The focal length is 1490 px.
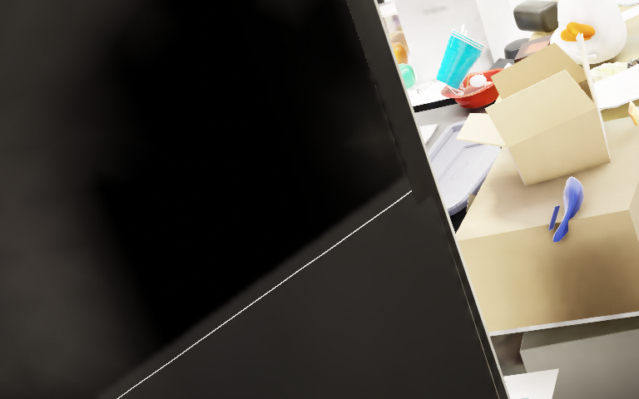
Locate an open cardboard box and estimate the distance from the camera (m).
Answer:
(539, 96), 2.446 m

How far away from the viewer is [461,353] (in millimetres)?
2213

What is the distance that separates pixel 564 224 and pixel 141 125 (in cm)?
67.7

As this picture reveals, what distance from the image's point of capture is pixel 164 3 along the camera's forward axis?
6.861 ft

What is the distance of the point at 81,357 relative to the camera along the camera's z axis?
2.419 meters

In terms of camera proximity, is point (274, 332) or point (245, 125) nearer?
point (245, 125)

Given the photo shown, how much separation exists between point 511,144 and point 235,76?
0.587 metres

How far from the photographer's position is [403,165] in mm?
2098

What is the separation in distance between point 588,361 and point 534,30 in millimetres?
1540

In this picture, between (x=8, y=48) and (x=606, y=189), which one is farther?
(x=606, y=189)

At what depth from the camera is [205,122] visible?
7.082 feet

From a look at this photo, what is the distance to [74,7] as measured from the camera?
2.134 metres

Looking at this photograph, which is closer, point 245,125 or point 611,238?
point 245,125

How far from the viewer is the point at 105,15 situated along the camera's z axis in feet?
6.974

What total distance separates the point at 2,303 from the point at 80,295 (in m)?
0.145

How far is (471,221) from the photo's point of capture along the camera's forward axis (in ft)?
8.094

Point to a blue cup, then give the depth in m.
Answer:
(457, 66), 3.639 m

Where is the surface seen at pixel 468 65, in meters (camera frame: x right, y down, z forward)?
(0.362, -0.328, 3.644)

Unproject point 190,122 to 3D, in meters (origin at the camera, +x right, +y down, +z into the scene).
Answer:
(-0.186, -0.112, 2.165)
